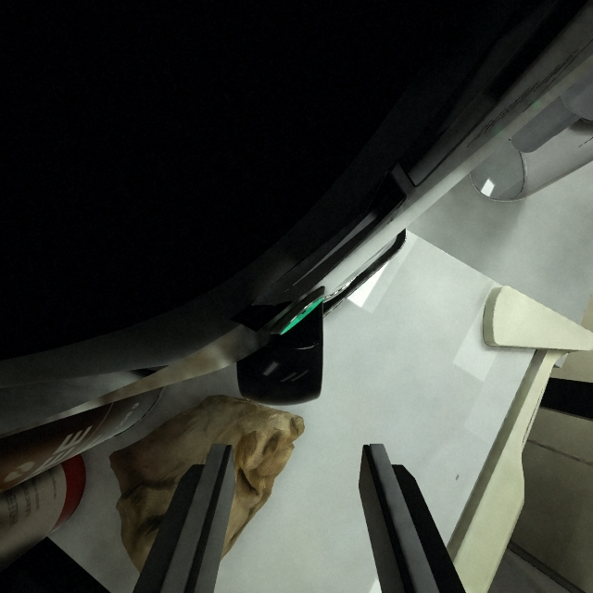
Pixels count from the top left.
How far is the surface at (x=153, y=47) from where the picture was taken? That's 6.3 cm.
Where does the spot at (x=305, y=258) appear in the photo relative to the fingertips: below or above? The spot at (x=305, y=258) appears above the fingertips in the photo.
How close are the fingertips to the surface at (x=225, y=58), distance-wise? That's about 12.3 cm.
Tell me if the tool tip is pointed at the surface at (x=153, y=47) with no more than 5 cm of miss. No.
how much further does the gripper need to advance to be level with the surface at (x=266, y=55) 1.2 cm or so.
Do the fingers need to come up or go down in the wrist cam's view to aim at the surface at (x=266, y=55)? Nudge it up.
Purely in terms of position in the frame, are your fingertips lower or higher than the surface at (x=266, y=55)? The fingertips are lower in the frame.
